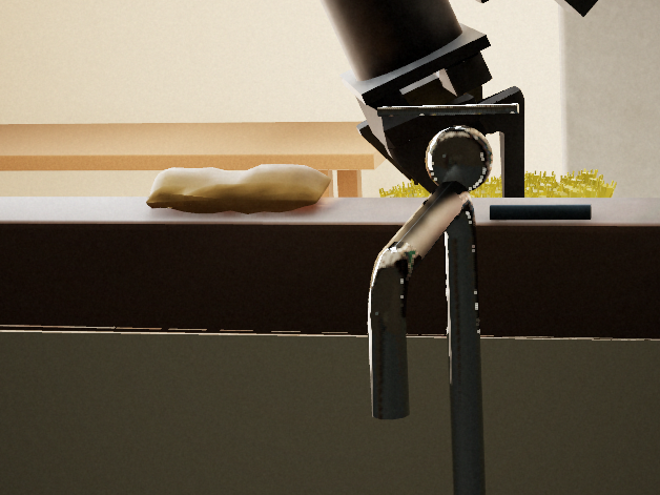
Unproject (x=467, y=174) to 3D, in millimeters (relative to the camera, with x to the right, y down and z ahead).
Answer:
(55, -29, 956)

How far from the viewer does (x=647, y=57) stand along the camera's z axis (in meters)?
1.900

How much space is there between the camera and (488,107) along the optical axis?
0.959 meters

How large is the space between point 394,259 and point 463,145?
0.428 ft

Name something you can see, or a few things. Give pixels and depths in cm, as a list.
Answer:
- dark flat bar [580, 209]: 102.9 cm

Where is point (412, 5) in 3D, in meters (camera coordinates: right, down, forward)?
(0.039, -0.115, 1.125)

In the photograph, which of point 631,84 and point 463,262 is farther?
point 631,84

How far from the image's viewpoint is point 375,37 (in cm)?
112.7

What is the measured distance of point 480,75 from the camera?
115.5cm

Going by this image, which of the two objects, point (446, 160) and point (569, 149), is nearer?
point (446, 160)

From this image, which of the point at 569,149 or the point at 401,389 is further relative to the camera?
the point at 569,149

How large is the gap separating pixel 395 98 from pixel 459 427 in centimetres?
20.8

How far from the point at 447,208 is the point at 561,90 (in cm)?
102.5

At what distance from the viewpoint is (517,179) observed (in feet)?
3.668

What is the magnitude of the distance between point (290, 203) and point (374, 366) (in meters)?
0.245

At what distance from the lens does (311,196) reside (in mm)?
1066

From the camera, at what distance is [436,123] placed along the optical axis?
1096 millimetres

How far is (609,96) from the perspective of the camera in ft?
6.279
